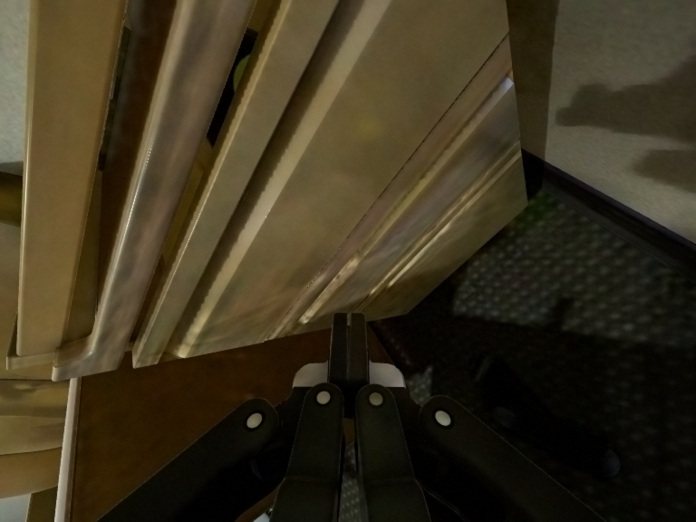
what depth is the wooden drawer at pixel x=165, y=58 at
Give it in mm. 98 mm
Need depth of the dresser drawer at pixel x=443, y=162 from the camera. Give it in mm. 238 mm
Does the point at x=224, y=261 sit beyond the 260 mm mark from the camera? no
